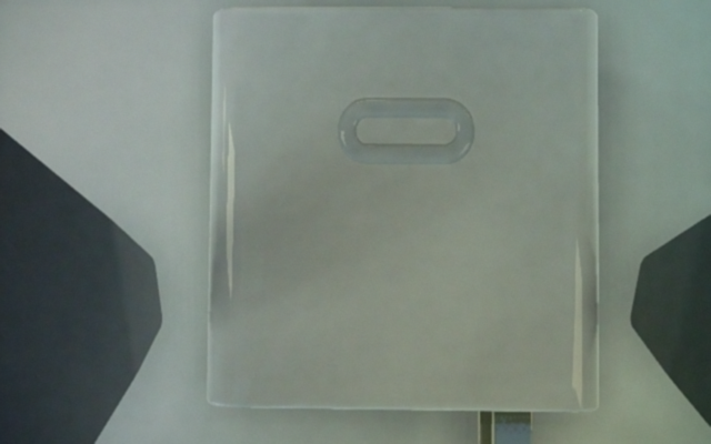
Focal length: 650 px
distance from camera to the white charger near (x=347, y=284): 9.5 centimeters
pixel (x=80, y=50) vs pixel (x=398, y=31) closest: Pixel (x=398, y=31)
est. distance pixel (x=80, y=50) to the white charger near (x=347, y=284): 7.3 centimeters
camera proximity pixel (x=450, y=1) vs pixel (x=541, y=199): Pixel (x=541, y=199)
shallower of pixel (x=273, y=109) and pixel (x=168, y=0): Pixel (x=273, y=109)
